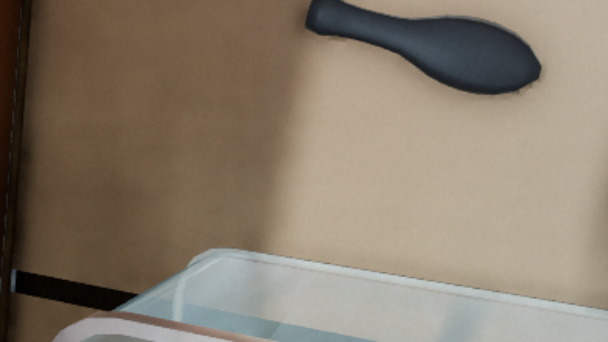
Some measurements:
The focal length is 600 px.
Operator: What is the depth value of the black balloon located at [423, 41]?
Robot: Roughly 0.122m.
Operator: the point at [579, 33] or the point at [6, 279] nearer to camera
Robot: The point at [579, 33].
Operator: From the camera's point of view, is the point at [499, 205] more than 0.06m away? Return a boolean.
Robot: True
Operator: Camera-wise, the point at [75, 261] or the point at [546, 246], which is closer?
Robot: The point at [546, 246].
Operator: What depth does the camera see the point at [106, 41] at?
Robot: Roughly 0.140m.
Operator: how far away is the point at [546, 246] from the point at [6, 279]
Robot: Roughly 0.124m.
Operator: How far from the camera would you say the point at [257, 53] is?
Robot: Roughly 0.133m.
